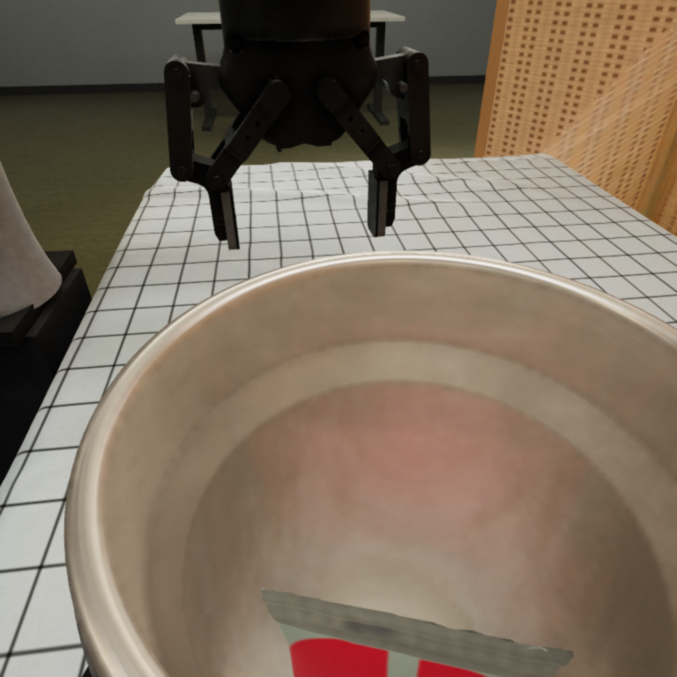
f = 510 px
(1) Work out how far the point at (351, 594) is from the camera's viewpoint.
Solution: Roughly 5 inches.
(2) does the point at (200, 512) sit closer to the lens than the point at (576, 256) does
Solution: Yes.
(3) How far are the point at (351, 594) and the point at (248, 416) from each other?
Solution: Roughly 3 inches.
